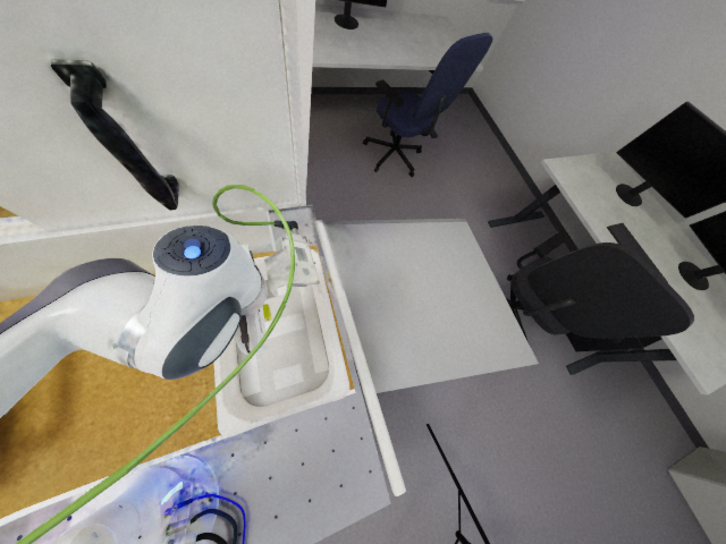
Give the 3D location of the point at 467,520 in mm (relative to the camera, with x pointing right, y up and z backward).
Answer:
(632, -1500, -1416)

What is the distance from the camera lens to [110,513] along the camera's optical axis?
1.573 feet

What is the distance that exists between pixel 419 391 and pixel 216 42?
1.846 metres

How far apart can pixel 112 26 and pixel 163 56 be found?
0.043 meters

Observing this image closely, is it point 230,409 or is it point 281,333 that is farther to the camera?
point 281,333

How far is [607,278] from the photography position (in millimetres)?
1052

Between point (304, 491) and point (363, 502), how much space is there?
0.611 feet

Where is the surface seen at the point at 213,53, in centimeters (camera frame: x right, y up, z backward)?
(-19.1, 28.0, -30.1)

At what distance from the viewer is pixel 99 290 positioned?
0.804ft

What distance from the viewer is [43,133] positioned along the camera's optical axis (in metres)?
0.322

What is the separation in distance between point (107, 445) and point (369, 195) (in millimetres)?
2117

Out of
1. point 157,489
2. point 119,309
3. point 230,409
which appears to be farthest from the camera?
point 157,489

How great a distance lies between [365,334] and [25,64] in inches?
35.68

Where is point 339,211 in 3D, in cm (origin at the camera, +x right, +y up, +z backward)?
(-20.7, 53.9, -208.9)

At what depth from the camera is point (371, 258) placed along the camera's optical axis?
1.056 meters

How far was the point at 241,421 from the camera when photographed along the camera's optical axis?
1.684 feet

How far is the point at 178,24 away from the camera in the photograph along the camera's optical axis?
10.64 inches

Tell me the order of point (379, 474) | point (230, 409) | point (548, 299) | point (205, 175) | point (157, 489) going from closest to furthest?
point (205, 175)
point (230, 409)
point (157, 489)
point (379, 474)
point (548, 299)

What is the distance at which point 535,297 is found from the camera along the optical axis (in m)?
1.542

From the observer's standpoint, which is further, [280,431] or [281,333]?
[280,431]

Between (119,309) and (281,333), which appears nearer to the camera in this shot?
(119,309)

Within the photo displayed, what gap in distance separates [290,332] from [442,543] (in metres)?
1.678

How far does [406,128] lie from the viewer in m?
1.948
